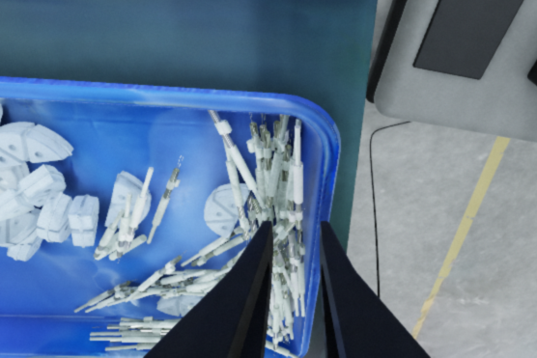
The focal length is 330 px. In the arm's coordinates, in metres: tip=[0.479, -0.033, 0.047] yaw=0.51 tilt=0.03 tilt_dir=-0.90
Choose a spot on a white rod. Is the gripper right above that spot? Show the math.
White rod: at (111, 299)
Where the gripper would land: (297, 177)
Error right in the image ≈ -0.143 m
Error up in the image ≈ -0.135 m
Image right, in the arm's axes = (cos(yaw), sin(yaw)) = (cos(0.51), sin(0.51)) = (0.873, 0.488)
Image up, in the arm's axes = (-sin(yaw), cos(yaw)) = (-0.488, 0.873)
Move = error right × image right + error up × image up = -0.143 × (0.873, 0.488) + (-0.135) × (-0.488, 0.873) = (-0.059, -0.188) m
New position = tip + move = (0.479, -0.033) + (-0.059, -0.188) = (0.420, -0.221) m
Distance to move = √((-0.059)² + (-0.188)²) = 0.197 m
Lined up (within 0.02 m)? 0.197 ≥ 0.02, so no
